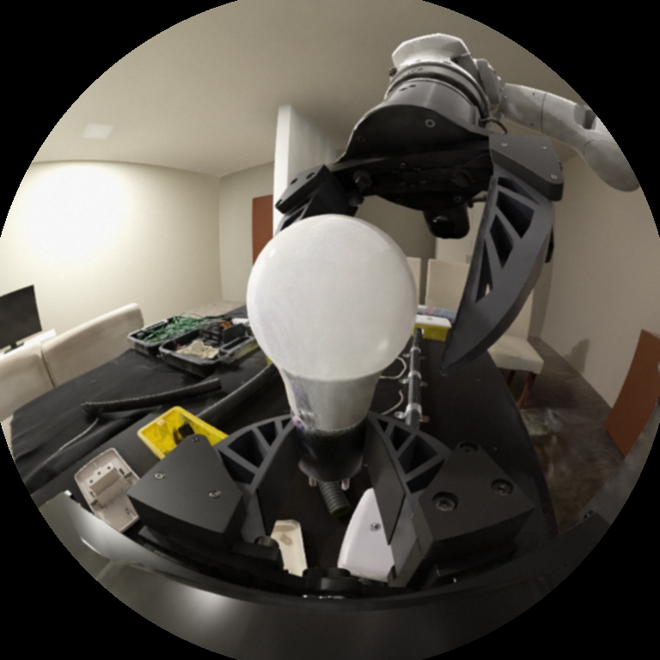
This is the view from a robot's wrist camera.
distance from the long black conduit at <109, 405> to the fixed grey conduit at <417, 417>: 19.5 inches
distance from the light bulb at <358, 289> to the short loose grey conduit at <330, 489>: 8.1 inches
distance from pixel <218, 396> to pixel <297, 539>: 10.6 inches
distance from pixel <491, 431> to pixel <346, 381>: 12.8 inches
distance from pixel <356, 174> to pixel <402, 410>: 12.5 inches
